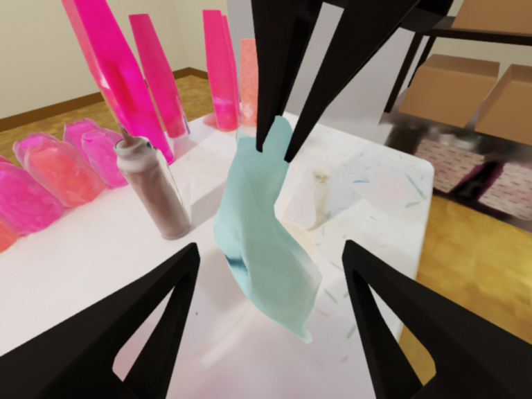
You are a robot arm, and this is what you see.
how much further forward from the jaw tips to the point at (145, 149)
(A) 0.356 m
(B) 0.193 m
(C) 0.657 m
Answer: (B) 0.193 m
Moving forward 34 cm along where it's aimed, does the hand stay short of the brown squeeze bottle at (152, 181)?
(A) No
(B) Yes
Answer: (A) No
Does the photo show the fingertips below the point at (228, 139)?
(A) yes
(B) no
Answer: (A) yes
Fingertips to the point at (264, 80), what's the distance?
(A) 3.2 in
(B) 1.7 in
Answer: (A) 3.2 in
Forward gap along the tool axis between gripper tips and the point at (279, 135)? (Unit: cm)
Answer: 1.4 cm
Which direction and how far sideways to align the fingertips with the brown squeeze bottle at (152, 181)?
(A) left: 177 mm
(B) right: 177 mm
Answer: (A) left: 177 mm
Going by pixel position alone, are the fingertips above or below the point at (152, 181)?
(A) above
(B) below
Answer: (B) below
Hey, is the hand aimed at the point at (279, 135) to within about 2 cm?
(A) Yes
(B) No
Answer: (B) No
